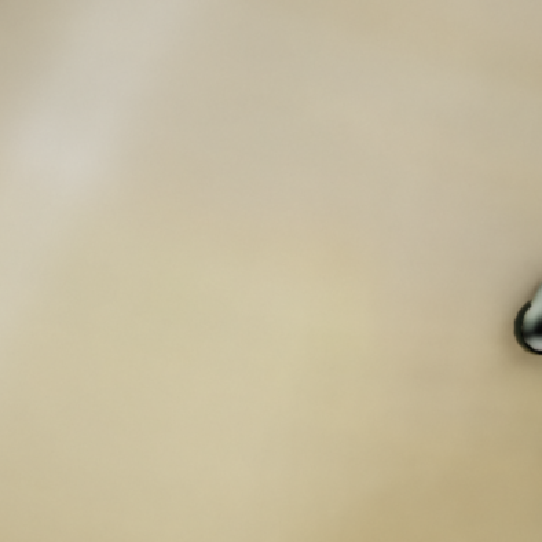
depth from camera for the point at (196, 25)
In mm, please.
Its depth is about 152 millimeters.
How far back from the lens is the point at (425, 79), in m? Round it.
About 0.15 meters.
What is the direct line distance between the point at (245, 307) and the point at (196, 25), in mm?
About 38 millimeters, straight-line.
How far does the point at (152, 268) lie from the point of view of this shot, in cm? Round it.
I'd estimate 16 centimeters.
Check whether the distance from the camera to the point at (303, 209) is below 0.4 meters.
Yes
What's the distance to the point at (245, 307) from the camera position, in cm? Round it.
I'd estimate 16 centimeters.
